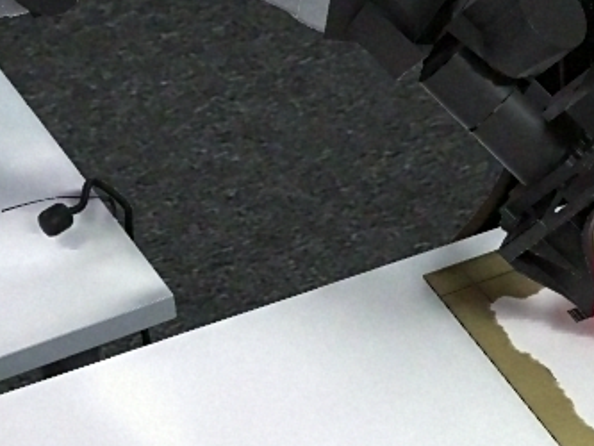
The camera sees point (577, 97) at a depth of 2.91 metres.
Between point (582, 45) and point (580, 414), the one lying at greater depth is point (582, 45).
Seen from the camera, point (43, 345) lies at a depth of 3.08 metres.
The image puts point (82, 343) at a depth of 3.10 metres.
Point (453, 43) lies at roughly 2.96 metres from the camera.
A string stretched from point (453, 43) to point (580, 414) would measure 0.27 metres.
